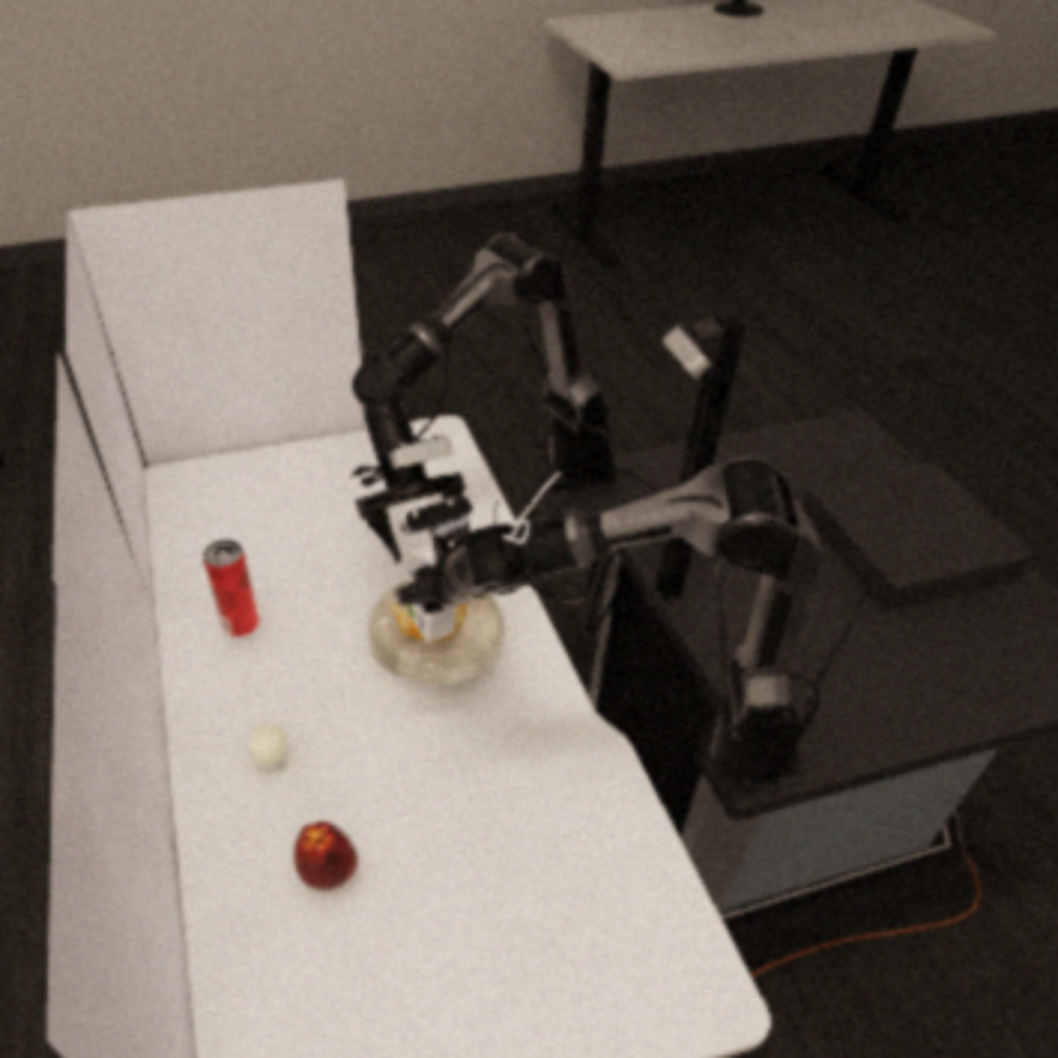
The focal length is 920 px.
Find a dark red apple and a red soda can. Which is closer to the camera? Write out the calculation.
Dark red apple: pixel (321, 859), depth ≈ 103.5 cm
Red soda can: pixel (240, 605), depth ≈ 131.3 cm
Comparison: 103.5 < 131.3
Answer: dark red apple
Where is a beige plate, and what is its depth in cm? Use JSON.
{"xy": [428, 670], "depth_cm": 128.7}
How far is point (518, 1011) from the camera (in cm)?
99.0
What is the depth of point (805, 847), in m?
1.557
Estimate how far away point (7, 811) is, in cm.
202.8
